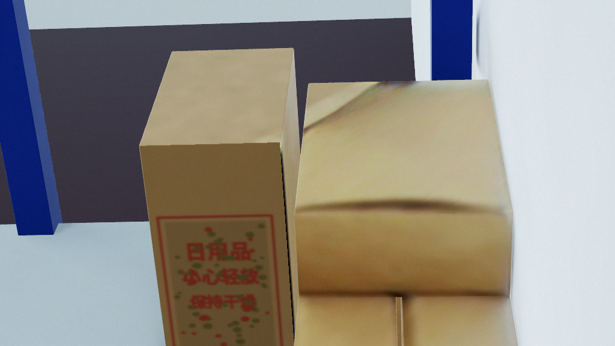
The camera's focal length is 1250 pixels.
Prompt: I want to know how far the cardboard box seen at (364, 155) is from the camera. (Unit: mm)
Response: 745 millimeters

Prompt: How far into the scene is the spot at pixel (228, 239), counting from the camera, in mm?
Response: 821 millimeters

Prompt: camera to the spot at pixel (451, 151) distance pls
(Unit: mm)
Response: 745 millimeters

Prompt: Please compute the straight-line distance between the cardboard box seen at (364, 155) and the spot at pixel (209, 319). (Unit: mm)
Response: 184 millimeters

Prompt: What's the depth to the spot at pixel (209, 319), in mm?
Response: 853 millimeters

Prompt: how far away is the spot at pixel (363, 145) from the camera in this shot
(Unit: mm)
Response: 757 millimeters

